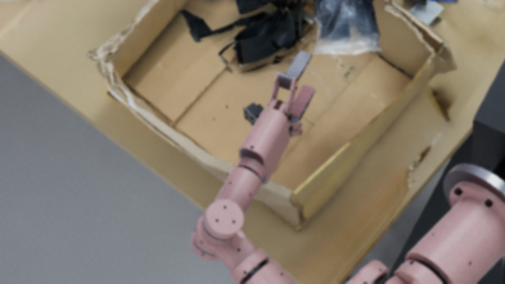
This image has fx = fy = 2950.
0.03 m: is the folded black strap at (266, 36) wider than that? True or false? True.
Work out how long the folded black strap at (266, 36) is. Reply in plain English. Measured along its longest side, the folded black strap at (266, 36) is about 0.14 m.
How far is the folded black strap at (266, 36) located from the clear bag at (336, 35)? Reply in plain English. A string stretched from the folded black strap at (266, 36) to the clear bag at (336, 35) would measure 0.29 m.
